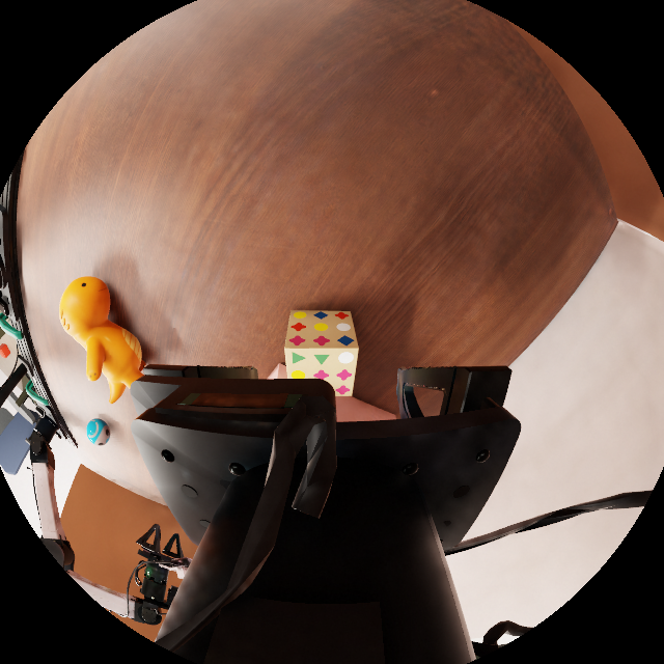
Depth to the surface at (498, 380), please. Report lengths in m. No need to be exact. 0.07
What depth would a depth sensor at the camera report for the patterned cube at (322, 355) (m)? No need to be exact. 0.18
So how far away from us is the surface at (178, 153) in this picture (m)? No need to be exact. 0.13
